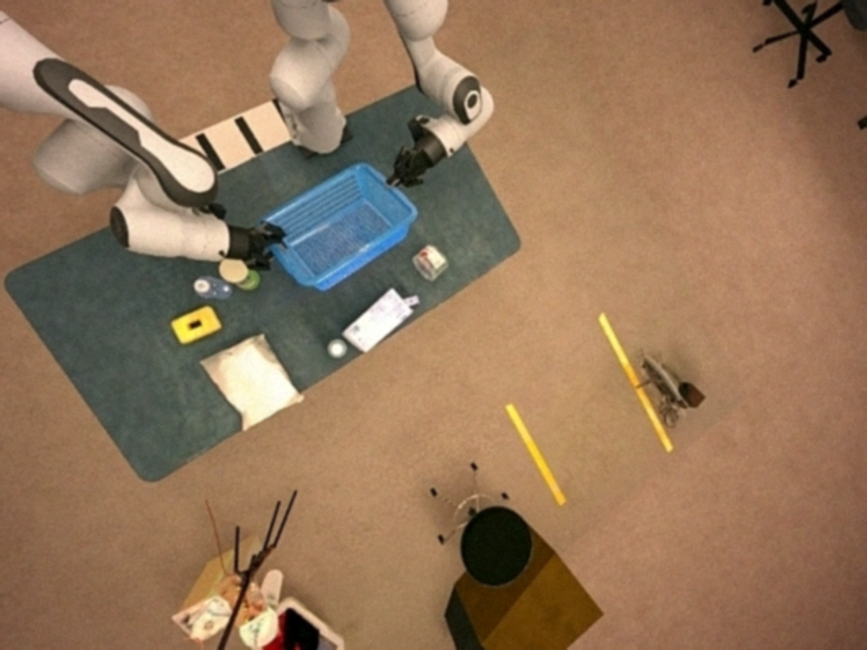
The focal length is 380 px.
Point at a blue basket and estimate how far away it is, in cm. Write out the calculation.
Pixel: (344, 264)
Edges: (280, 263), (395, 186)
Size in pixels = √((395 - 280)² + (263 - 186)²) = 138 px
Physical size ≈ 35.1 cm
Distance from the camera = focal length · physical size / size in pixels = 380 · 35.1 / 138 = 96.7 cm
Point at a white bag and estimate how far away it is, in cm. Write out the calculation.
Pixel: (260, 377)
Edges: (231, 347), (273, 412)
Size in pixels = √((273 - 231)² + (412 - 347)²) = 77 px
Physical size ≈ 23.2 cm
Distance from the camera = focal length · physical size / size in pixels = 380 · 23.2 / 77 = 114.5 cm
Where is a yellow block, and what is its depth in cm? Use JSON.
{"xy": [206, 321], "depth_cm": 112.5}
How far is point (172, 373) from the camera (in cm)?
112.3
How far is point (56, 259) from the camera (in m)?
1.066
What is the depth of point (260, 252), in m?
0.892
